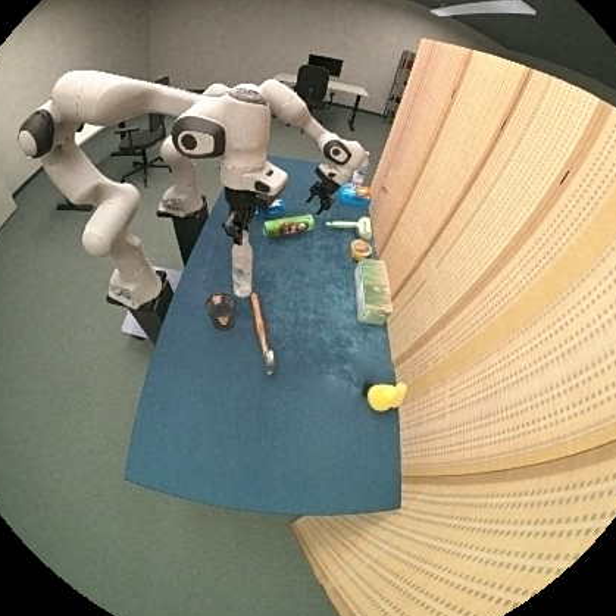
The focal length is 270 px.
depth to the mesh pen holder at (219,303):
854 millimetres
real distance point (96,322) to the mesh pen holder at (219,303):
1315 millimetres
the green chips can at (296,227) depth estimate:
1101 millimetres
